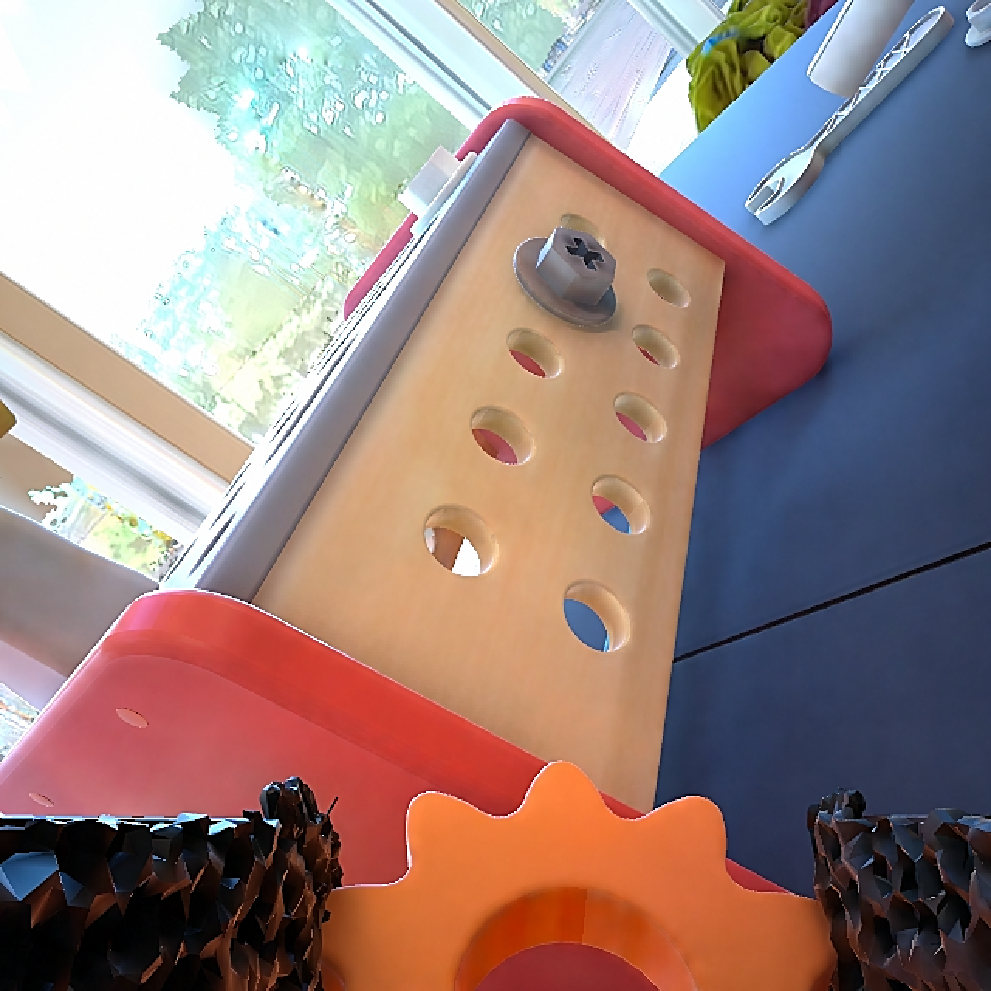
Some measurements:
**What does the grey toy bolt @ (545, 270) measure across? I need it in inches.**
1.3 inches

**Which is closer to where the photo was taken from, the orange toy gear or the grey toy wrench?**
The orange toy gear

